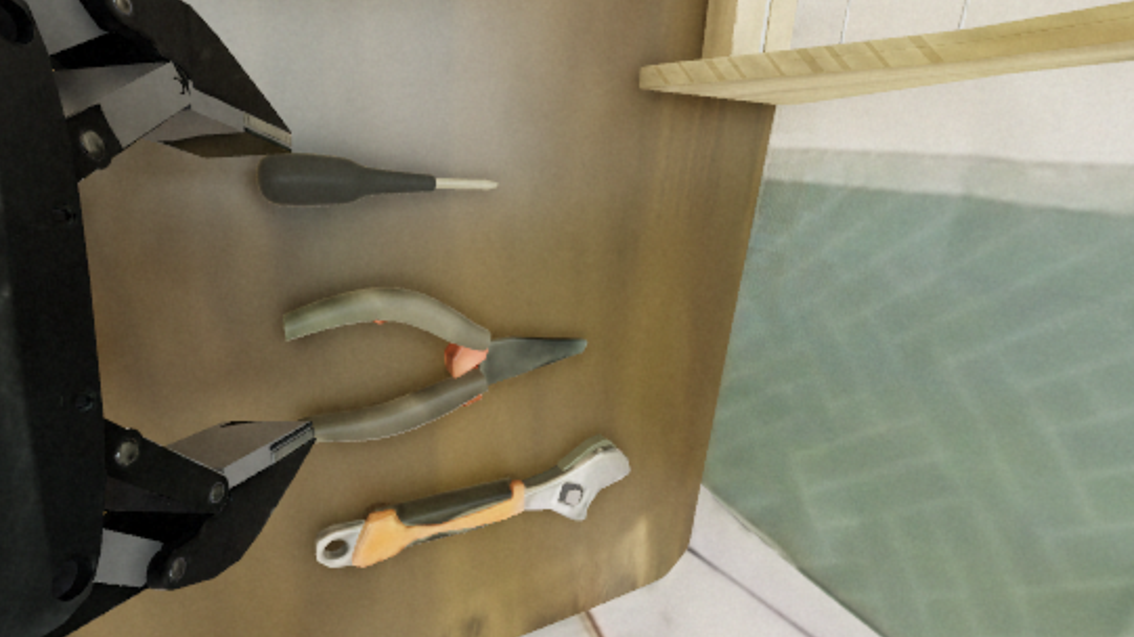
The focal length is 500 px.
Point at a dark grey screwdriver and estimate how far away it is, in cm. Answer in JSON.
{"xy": [332, 183], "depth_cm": 20.4}
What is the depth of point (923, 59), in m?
0.19
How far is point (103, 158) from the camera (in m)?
0.09
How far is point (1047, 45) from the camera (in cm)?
16.6
